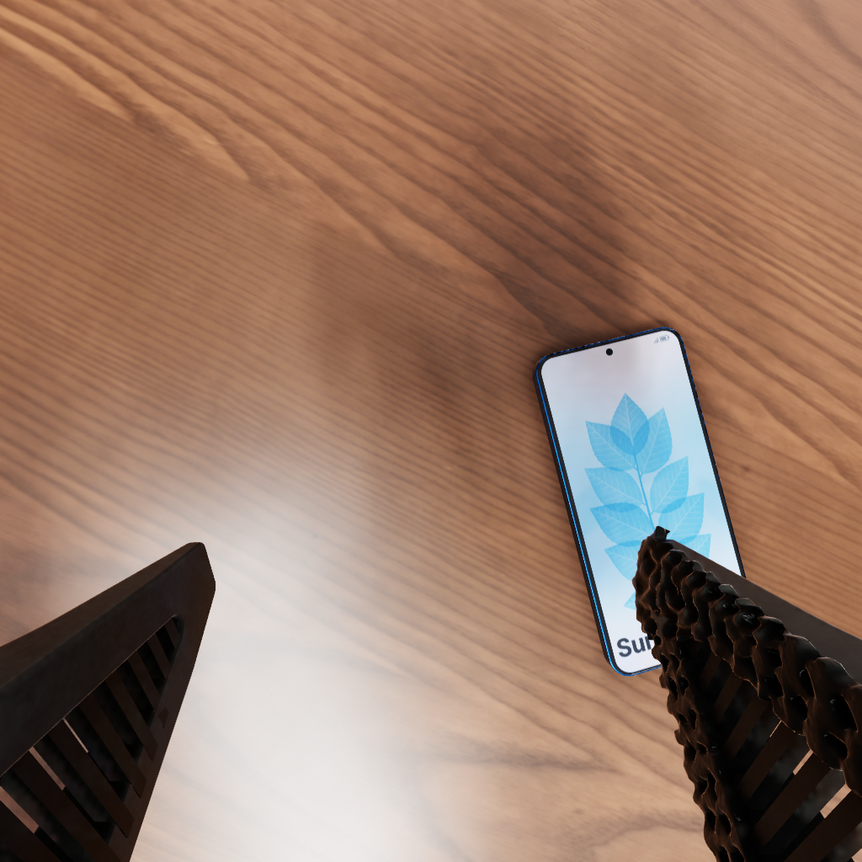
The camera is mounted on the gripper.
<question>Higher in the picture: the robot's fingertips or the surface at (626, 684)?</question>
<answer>The robot's fingertips are higher in the picture.</answer>
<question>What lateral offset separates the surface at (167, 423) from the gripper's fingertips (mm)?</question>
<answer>120 millimetres left, more or less.</answer>
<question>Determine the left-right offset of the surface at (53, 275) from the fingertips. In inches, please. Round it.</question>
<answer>7 inches left to line up with the surface at (53, 275).</answer>
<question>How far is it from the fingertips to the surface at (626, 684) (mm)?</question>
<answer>I estimate 183 millimetres.</answer>
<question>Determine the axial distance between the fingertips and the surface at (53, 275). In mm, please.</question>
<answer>It's 142 millimetres.</answer>
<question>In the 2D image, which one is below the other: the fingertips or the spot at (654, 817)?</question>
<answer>The spot at (654, 817) appears below the fingertips in the 2D image.</answer>
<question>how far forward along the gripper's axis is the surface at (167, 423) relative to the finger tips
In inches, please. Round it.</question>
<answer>About 4 inches.</answer>
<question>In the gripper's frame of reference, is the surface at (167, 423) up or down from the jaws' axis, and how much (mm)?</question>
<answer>The up/down move of the end effector in its own frame that lines it up with the surface at (167, 423) is 25 millimetres down.</answer>
